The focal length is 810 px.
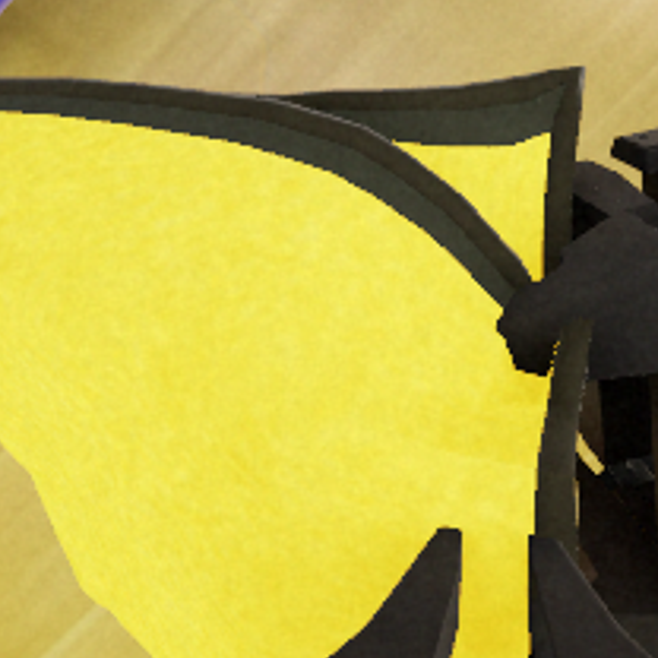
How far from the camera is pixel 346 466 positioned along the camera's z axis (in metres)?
0.112

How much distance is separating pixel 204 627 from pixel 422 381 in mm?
61

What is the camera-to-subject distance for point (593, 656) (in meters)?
0.068

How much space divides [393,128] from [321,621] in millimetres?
88

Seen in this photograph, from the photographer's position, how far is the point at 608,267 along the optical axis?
12.3cm

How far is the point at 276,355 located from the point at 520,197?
0.059 metres

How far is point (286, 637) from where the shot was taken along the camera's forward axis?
0.121 meters

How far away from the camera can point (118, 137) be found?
0.162 metres

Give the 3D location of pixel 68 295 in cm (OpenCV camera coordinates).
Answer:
(-3.8, -0.4, 13.7)

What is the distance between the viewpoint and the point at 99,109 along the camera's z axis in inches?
6.74

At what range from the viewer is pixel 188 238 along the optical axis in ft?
0.446

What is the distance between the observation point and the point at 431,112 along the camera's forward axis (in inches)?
6.11

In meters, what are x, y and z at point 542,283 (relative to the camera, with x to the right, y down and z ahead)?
(0.035, -0.008, 0.131)

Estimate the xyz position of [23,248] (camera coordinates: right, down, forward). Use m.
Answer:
(-0.047, -0.012, 0.147)

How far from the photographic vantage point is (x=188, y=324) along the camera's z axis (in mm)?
125
